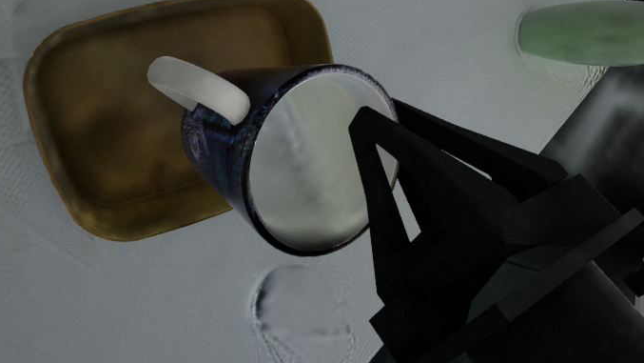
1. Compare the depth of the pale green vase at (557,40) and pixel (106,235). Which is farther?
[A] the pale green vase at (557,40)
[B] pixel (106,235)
[A]
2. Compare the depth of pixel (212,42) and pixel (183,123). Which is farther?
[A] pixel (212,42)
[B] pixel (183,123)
[A]
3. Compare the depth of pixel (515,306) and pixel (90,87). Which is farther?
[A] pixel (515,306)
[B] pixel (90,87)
[B]
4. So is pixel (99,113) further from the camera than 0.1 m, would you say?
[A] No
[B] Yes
[B]
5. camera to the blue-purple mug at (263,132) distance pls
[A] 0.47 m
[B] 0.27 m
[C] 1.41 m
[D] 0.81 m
[B]
